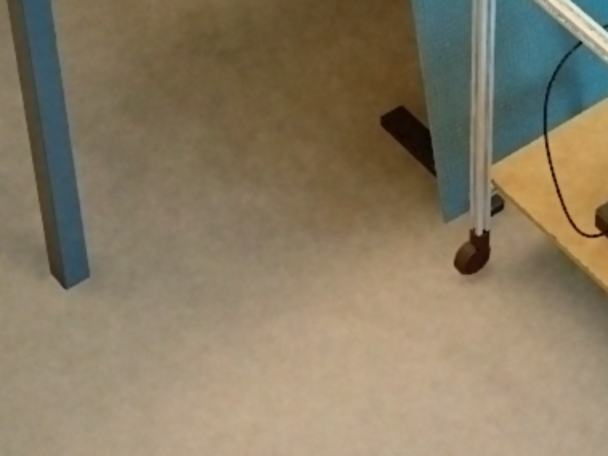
> Judge whether the point at (x=82, y=52) lies more than 200 centimetres away from the camera. Reply YES or NO.
YES
> Could you estimate how far the point at (x=0, y=228) is from the camera, in cm? No need to be exact. Spell it out.
three hundred seventy-seven centimetres
> Find the depth of the point at (x=578, y=350). [cm] No need to be exact. Spell it out.
three hundred sixty centimetres
> Work out how far the point at (x=0, y=98) is from the camera's viewpoint. [cm] No need to be exact. Spell it out.
three hundred ninety-three centimetres
> the depth at the point at (x=448, y=275), in cm? No need to be exact. Spell it out.
three hundred sixty-nine centimetres
> What's the camera's distance to the point at (x=478, y=427), in cm? No need to be exact. Spell it out.
three hundred fifty-three centimetres
> What's the z-distance of the point at (x=321, y=315) from the camera, in cm? No need to be exact. Spell it out.
three hundred sixty-six centimetres
